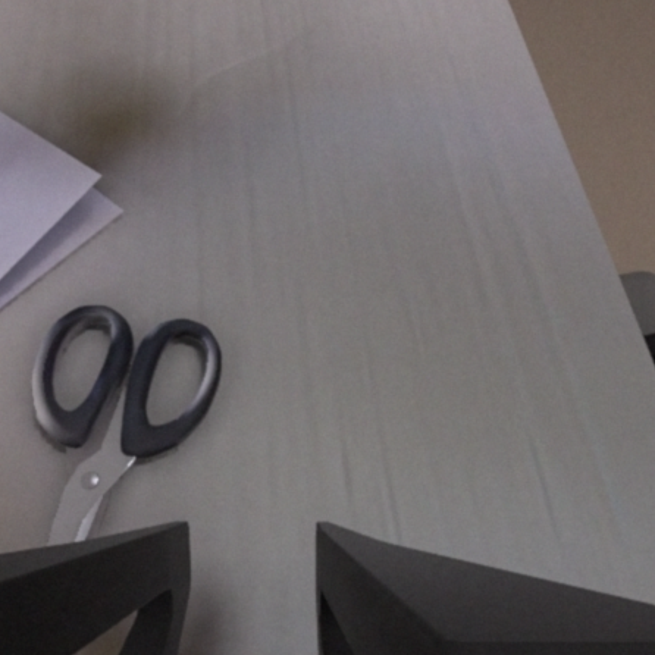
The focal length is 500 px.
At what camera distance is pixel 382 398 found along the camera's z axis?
174 mm

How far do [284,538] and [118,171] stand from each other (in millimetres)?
170

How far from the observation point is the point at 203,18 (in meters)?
0.273

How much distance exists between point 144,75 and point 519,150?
180mm

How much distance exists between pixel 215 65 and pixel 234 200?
87mm

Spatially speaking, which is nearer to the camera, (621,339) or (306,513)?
(306,513)

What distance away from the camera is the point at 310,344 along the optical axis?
0.599 feet

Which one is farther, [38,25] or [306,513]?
[38,25]

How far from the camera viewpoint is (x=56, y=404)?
0.512 feet

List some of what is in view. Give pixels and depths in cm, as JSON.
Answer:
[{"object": "black handled scissors", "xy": [115, 429], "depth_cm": 15.5}]

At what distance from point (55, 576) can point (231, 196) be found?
190mm

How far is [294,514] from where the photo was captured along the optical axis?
0.498 feet

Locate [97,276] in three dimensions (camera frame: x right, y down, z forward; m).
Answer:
(-0.090, -0.019, 0.191)

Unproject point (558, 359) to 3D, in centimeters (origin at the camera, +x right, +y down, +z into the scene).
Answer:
(8.3, 1.2, 18.6)

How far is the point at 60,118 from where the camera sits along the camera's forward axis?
23.2 centimetres

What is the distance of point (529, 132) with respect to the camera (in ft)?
0.799

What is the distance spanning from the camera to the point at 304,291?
194mm

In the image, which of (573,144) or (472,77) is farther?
(573,144)
